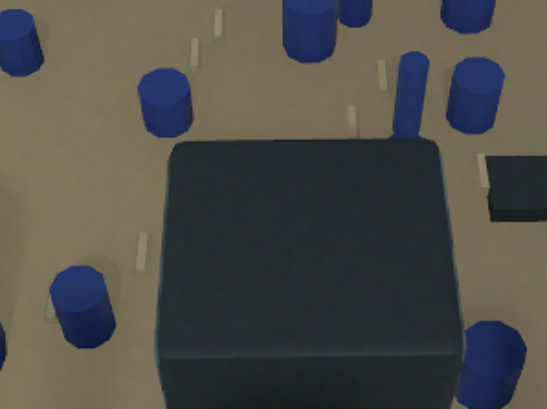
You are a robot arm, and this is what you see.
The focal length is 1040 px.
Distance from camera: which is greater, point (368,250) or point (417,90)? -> point (417,90)
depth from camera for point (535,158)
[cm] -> 21.5 centimetres
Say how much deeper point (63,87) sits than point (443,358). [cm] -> 9.0 centimetres
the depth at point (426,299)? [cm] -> 15.0 centimetres
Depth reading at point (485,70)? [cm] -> 21.9 centimetres
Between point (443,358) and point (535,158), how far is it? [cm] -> 8.2 centimetres
